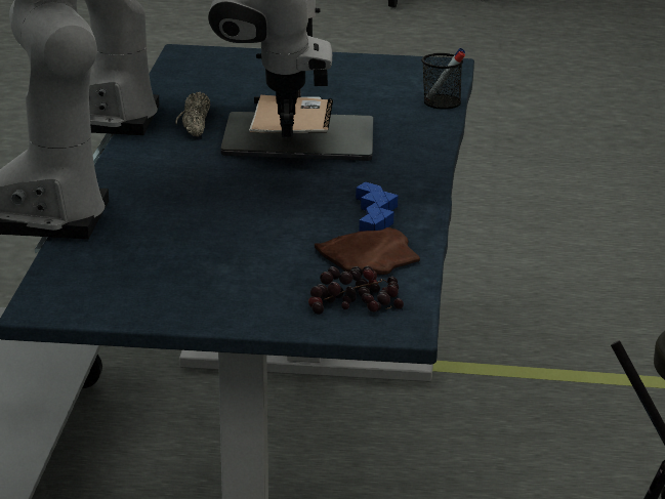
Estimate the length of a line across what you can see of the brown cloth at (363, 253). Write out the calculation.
True size ≈ 15.0 cm
Edges: (326, 258), (409, 248)
Apparent size = √((409 − 326)² + (258 − 248)²) = 84 px
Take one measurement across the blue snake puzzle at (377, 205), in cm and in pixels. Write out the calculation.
True size ≈ 6.9 cm
Edges: (360, 207), (397, 204)
Apparent size = √((397 − 360)² + (207 − 204)²) = 37 px
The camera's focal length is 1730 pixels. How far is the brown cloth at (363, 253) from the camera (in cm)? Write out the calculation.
Depth = focal length × true size ÷ apparent size = 1730 × 15.0 ÷ 84 = 308.9 cm
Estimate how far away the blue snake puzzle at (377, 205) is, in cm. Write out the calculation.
Depth = focal length × true size ÷ apparent size = 1730 × 6.9 ÷ 37 = 322.6 cm
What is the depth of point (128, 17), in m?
3.449
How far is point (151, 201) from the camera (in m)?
3.246
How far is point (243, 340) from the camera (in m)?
2.784
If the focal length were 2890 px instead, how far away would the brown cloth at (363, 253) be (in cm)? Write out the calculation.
Depth = focal length × true size ÷ apparent size = 2890 × 15.0 ÷ 84 = 516.1 cm
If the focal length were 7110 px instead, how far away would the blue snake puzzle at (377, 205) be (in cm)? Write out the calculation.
Depth = focal length × true size ÷ apparent size = 7110 × 6.9 ÷ 37 = 1325.9 cm
